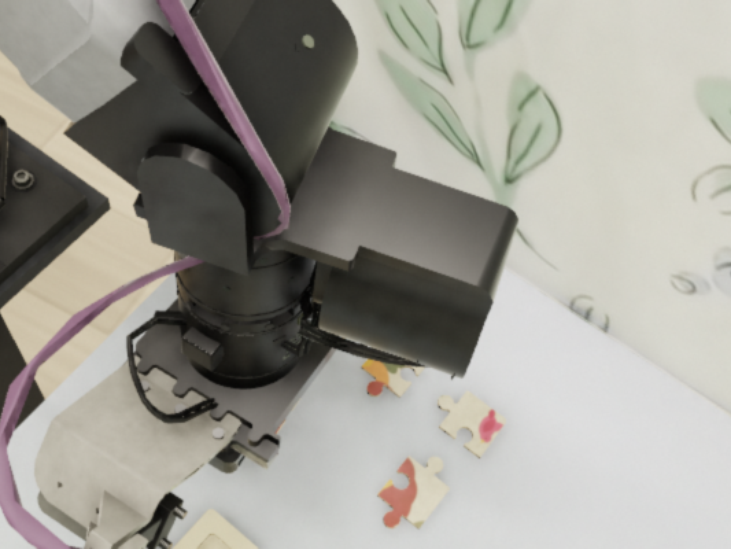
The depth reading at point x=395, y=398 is 550 millimetres.
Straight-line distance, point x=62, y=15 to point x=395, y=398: 352 millimetres.
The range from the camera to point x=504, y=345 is 575 millimetres.
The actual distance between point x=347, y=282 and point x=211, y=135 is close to 90 millimetres.
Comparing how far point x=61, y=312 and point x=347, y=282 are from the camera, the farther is point x=61, y=312.
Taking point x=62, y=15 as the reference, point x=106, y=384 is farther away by 158 millimetres.
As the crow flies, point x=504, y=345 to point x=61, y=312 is 946 millimetres.
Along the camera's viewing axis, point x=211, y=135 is 260 millimetres out.
